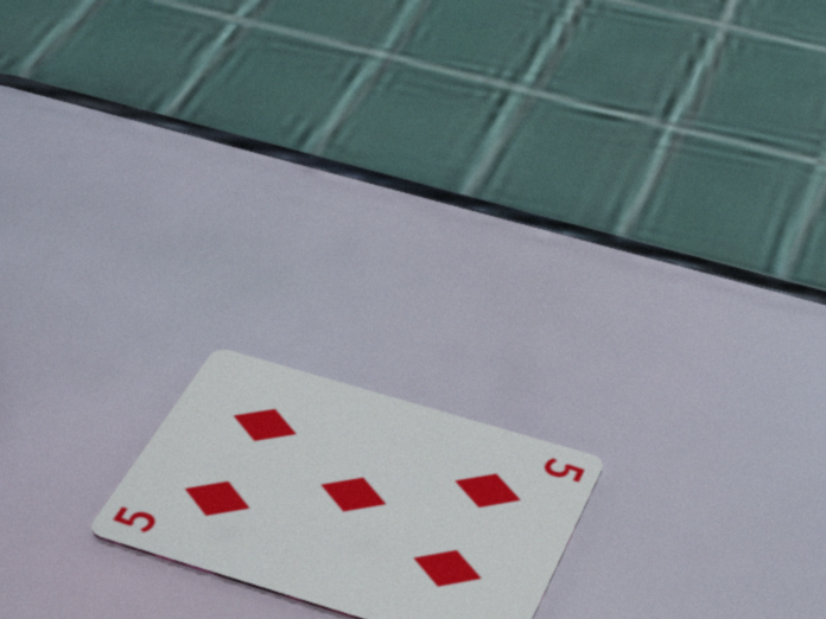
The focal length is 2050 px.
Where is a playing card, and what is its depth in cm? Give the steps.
Pixel: (402, 555)
Edges: (153, 437), (558, 563)
Apparent span = sqrt((558 - 153)**2 + (563 - 437)**2) = 424 px
Actual span ~ 8.6 cm
Depth = focal length * actual span / apparent span = 2050 * 8.6 / 424 = 41.6 cm
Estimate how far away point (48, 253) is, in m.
0.450
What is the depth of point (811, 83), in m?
0.519
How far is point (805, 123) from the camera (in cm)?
50.7
